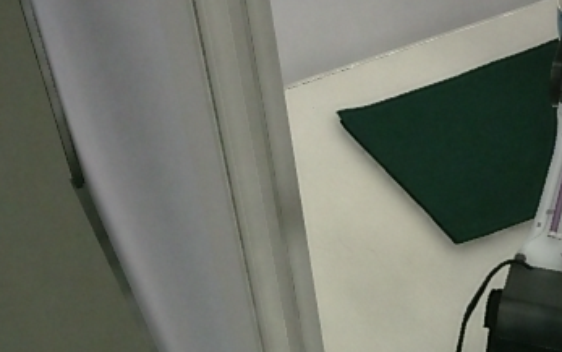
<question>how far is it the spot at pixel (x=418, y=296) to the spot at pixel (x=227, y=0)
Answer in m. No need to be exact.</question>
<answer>0.87</answer>
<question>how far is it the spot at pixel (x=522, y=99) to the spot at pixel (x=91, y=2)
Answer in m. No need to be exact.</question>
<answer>0.90</answer>
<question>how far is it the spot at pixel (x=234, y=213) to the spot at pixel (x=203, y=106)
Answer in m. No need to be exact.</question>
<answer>0.05</answer>
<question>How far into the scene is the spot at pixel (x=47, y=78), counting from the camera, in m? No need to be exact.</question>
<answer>1.59</answer>
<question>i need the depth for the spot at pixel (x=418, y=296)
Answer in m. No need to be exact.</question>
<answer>1.30</answer>
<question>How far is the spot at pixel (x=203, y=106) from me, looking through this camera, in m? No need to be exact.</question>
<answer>0.53</answer>
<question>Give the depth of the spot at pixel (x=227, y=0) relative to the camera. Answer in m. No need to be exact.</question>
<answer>0.48</answer>
